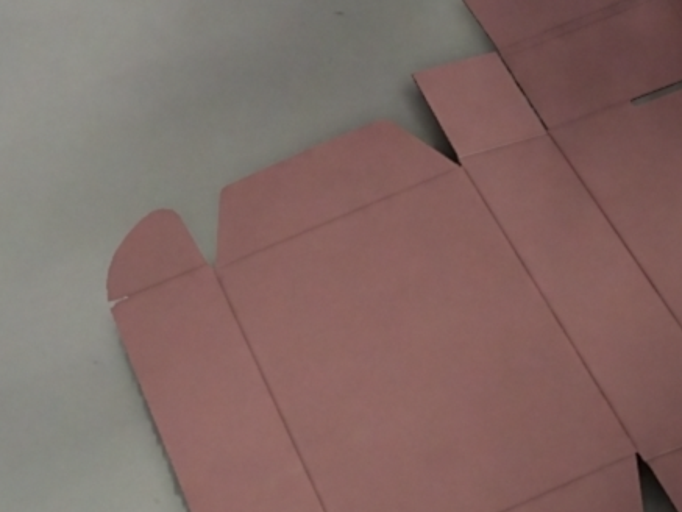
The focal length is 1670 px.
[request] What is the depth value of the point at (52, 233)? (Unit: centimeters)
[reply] 63.5 cm.
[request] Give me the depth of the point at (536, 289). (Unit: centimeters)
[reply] 58.6 cm.
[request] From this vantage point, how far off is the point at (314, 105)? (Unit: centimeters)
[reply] 66.2 cm.
